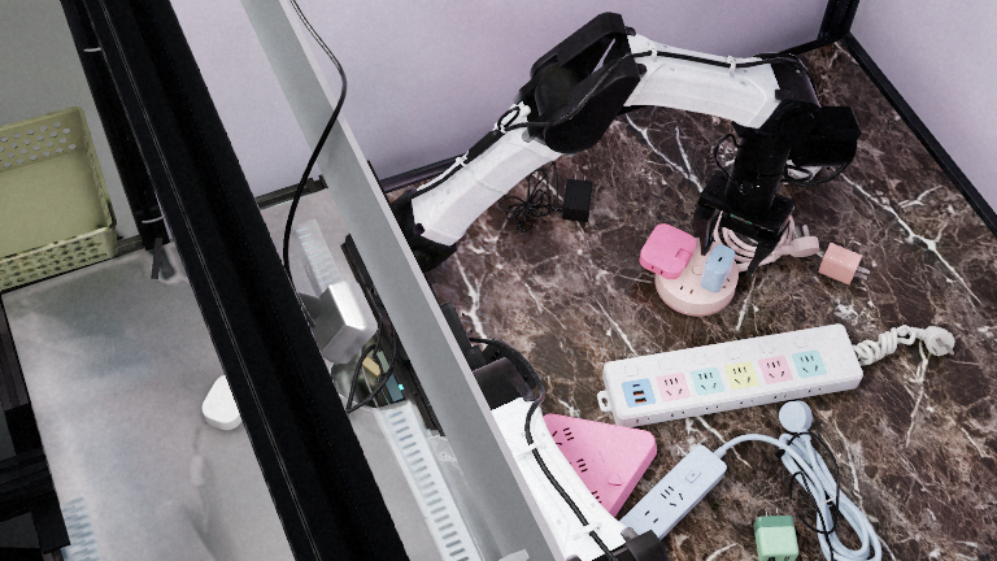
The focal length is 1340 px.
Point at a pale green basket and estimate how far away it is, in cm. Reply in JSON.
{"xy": [39, 196], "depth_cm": 173.7}
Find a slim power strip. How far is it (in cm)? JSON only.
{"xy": [691, 473], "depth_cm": 151.4}
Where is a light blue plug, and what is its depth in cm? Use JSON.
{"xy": [714, 279], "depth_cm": 163.0}
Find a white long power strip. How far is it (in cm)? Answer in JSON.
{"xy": [702, 383], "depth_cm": 157.7}
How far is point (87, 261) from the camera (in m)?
1.677
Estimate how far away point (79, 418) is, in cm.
156.3
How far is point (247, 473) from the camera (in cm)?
152.9
